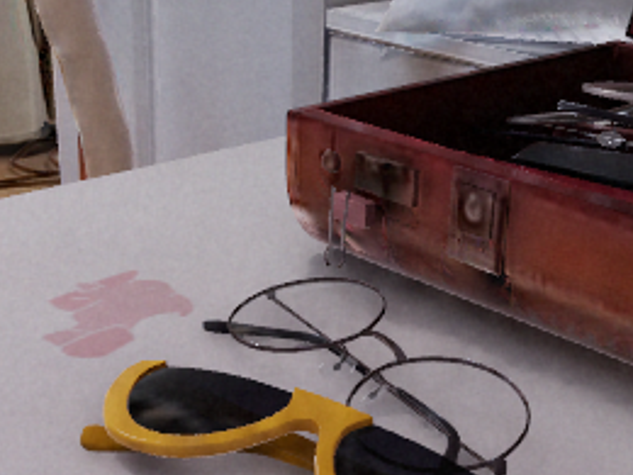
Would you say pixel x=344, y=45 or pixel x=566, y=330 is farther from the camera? pixel x=344, y=45
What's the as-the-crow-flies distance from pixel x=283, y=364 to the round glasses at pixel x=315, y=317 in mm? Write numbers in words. eighteen millimetres
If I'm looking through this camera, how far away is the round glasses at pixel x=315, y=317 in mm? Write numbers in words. four hundred five millimetres
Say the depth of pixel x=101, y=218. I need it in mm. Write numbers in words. five hundred thirty millimetres
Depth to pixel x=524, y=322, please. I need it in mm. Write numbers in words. four hundred thirty-nine millimetres
